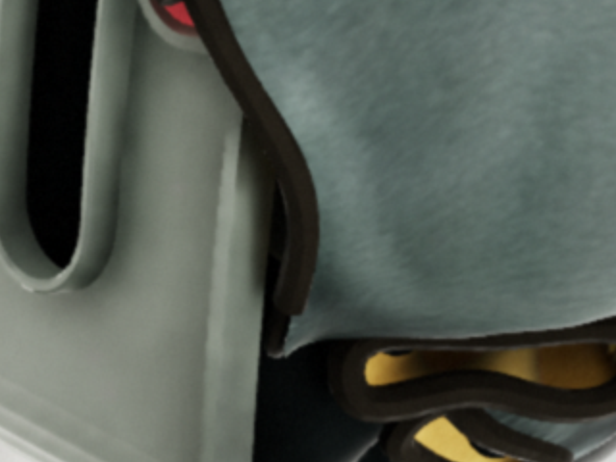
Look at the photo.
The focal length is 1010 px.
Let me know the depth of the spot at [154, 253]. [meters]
approximately 0.180 m
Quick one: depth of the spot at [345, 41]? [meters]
approximately 0.143 m
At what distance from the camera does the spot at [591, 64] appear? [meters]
approximately 0.152 m
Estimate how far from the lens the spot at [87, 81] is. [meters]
approximately 0.198 m
